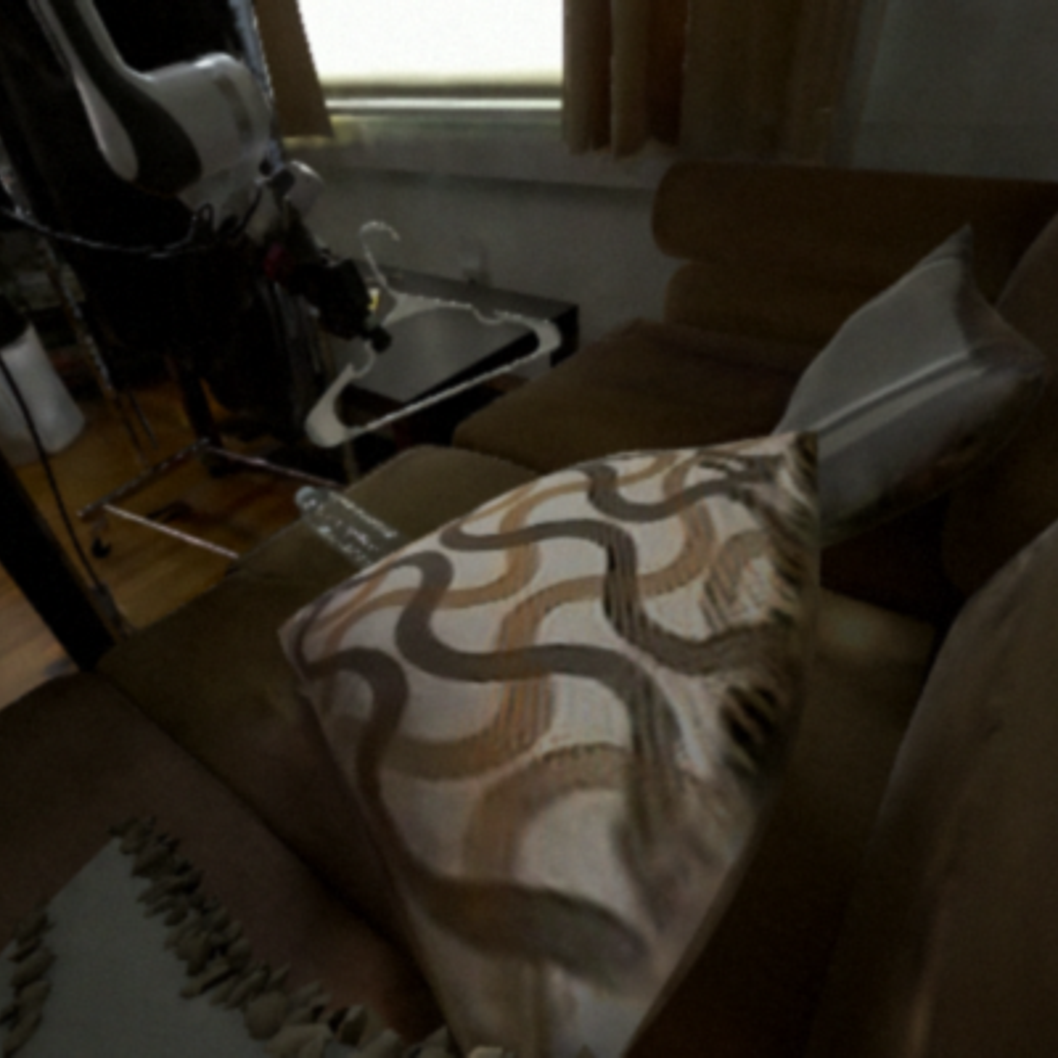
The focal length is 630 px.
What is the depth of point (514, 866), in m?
0.266
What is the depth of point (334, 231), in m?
2.326
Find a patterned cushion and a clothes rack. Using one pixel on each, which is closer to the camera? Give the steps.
Patterned cushion: at (569, 818), depth ≈ 27.6 cm
Clothes rack: at (48, 263), depth ≈ 125.4 cm
Depths: 27.6 < 125.4
Answer: patterned cushion
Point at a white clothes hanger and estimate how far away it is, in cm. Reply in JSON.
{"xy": [318, 432], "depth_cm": 71.9}
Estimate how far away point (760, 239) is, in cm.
116.3
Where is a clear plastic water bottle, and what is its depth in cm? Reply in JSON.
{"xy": [342, 522], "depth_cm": 72.1}
